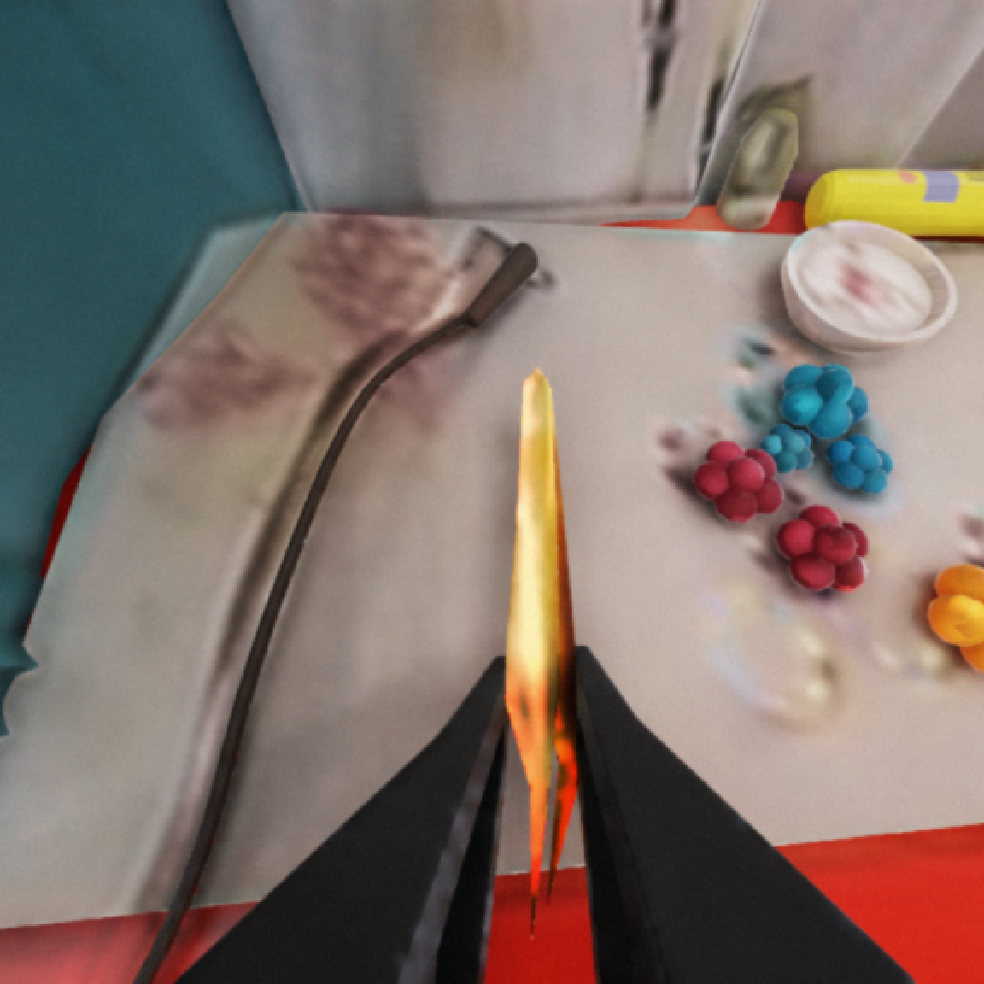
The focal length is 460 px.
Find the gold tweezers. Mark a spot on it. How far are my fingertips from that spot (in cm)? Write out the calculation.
Where the fingertips would meet: at (541, 672), depth ~ 10.9 cm
Gold tweezers: at (538, 670), depth ~ 10.0 cm
Ahead = object depth - fingertip depth = 10.0 - 10.9 = -0.9 cm
Right of the fingertips ~ 0.0 cm
Down from the fingertips ~ -0.4 cm
Distance = sqrt(ahead**2 + right**2 + down**2) = sqrt((-0.9)**2 + 0.0**2 + (-0.4)**2) = 1.0 cm
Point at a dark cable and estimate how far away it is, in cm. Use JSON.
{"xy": [508, 279], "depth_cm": 17.7}
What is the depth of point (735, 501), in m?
0.143
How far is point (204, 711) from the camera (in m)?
0.125
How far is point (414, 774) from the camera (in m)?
0.063
